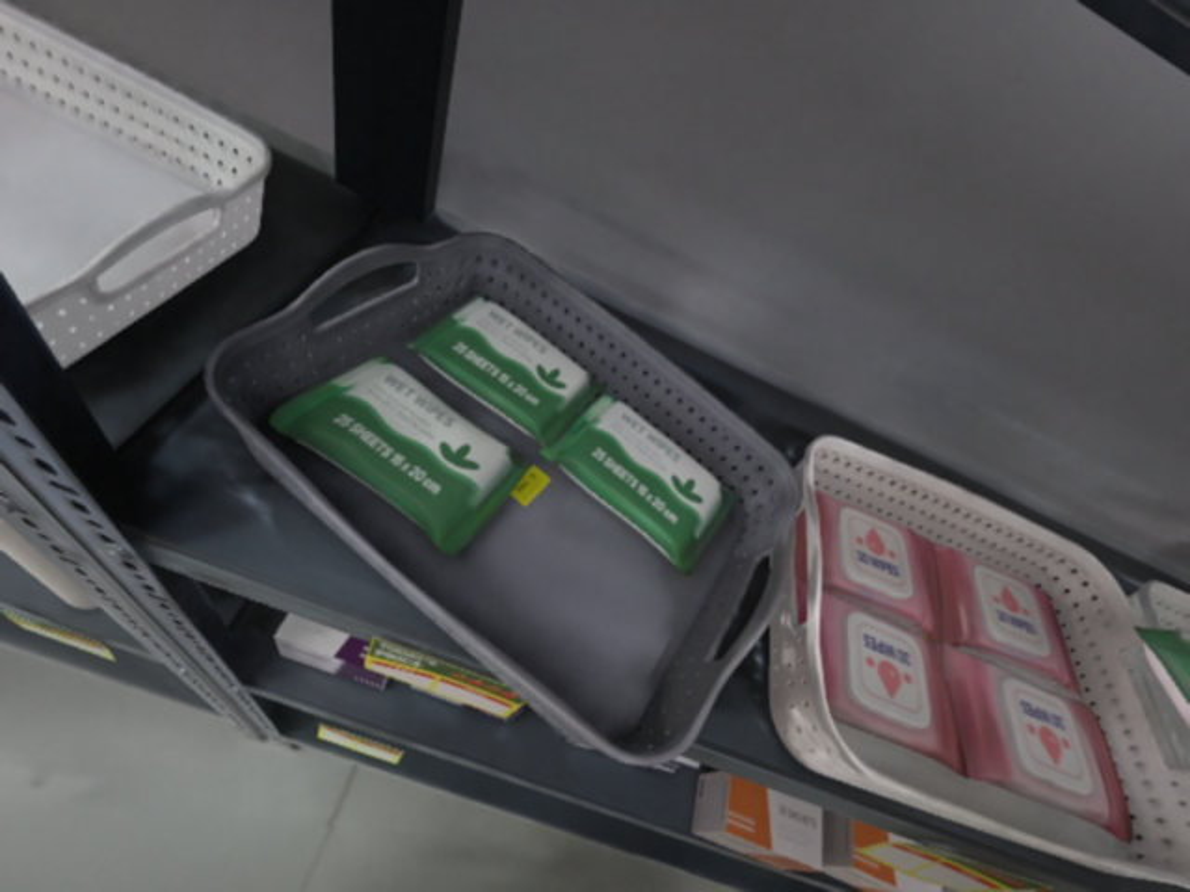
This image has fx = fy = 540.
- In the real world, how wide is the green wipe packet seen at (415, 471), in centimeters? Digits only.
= 8.0
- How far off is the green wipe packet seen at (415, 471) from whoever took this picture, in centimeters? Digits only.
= 34.4
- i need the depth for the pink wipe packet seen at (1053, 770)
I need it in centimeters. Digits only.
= 38.9
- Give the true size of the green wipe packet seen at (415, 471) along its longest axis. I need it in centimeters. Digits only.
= 14.8
